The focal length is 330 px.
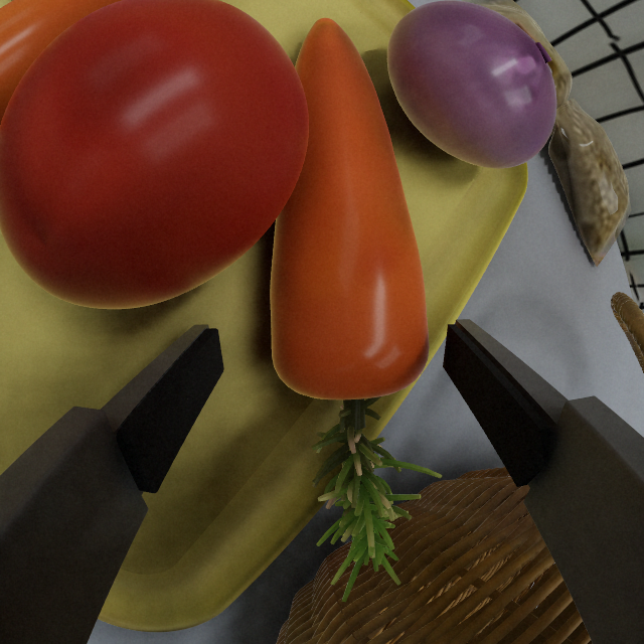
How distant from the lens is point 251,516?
0.337ft

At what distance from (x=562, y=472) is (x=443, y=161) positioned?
0.468ft

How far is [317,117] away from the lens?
0.082 m

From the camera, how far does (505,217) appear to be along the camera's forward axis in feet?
0.435

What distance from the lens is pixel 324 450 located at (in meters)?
0.108

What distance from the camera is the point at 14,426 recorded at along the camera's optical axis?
73 millimetres

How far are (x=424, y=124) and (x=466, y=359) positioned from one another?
91mm

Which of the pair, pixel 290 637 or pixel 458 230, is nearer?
pixel 290 637

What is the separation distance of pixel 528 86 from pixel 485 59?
19 mm

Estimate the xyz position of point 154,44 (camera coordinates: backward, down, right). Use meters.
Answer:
(-0.030, -0.037, -0.022)

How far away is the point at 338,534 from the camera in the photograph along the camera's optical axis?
83mm

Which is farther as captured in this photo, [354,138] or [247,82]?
[354,138]

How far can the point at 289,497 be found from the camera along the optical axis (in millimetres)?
102

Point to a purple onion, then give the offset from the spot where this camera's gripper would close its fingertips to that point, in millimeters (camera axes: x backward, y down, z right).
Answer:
(472,117), offset (-6, -76, 48)

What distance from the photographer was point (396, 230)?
78mm

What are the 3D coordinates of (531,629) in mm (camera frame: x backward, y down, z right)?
(-39, 67, 45)

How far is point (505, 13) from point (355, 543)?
0.996ft

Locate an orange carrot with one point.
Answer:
(317, 302)

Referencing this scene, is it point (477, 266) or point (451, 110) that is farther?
point (477, 266)

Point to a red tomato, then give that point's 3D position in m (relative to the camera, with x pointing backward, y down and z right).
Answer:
(156, 188), at (-0.038, -0.018, -0.022)
